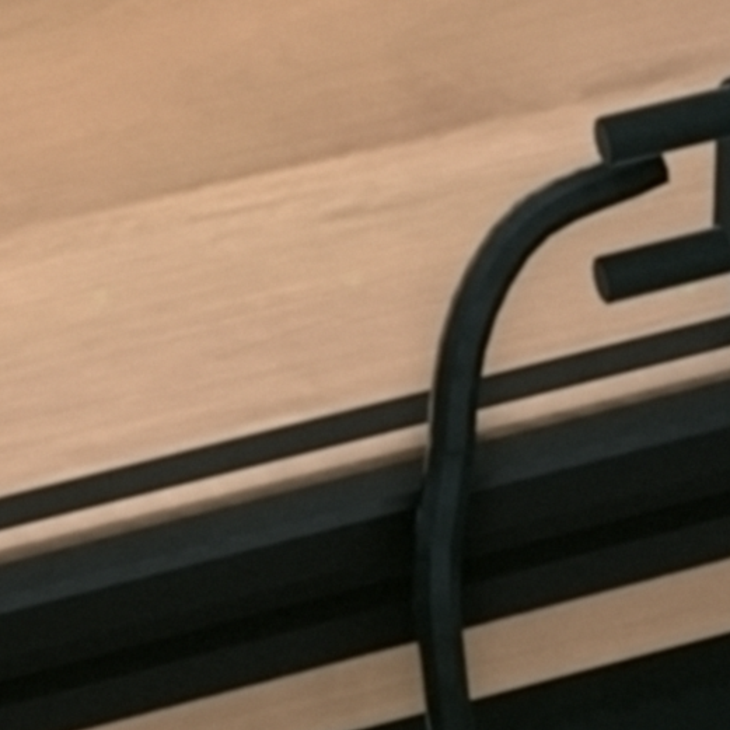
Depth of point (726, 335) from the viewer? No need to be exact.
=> 18 inches
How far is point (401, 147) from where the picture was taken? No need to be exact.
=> 20 inches
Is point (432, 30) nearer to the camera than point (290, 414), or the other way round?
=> point (290, 414)
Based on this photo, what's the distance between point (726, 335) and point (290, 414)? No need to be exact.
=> 2 inches
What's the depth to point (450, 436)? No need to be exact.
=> 17 inches
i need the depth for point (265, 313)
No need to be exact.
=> 18 inches
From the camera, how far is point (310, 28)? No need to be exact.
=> 21 inches
